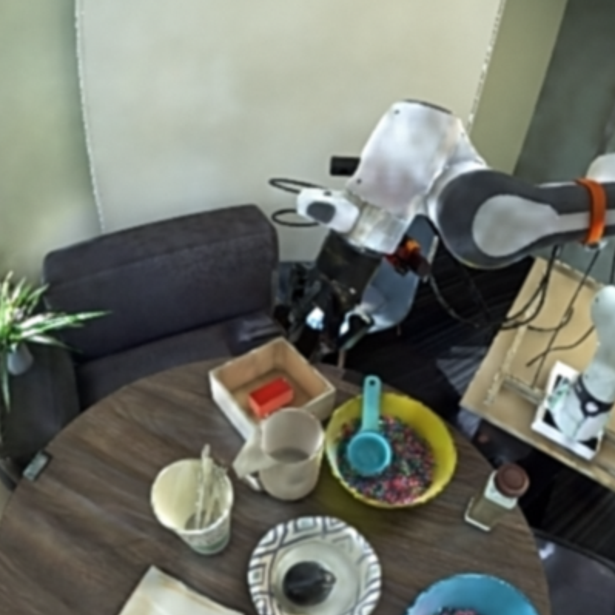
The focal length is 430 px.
1. For the log: distance between point x=329, y=51 and the utensil at x=367, y=460 (millimeters)? Tell me briefly.
approx 1550 mm
2. Identify the one closer to the camera: the off-white container at x=295, y=455 or the blue bowl at x=447, y=594. Tell me briefly.
The blue bowl.
3. The utensil at x=367, y=460 — depth (millimeters)? Tell me briefly.
Estimated at 551 mm.
4. Which is farther away in this picture, the red block at x=261, y=406 or the potted plant at x=5, y=333? Tell me briefly.
The potted plant sits farther back.
5. At what distance from the camera does point x=184, y=469 appear (millimeters)? Tell me briefly.
Depth: 441 mm.
6. What's the z-distance of point x=329, y=51 from the camera (millimeters)? Tell me briefly.
Approximately 1506 mm.
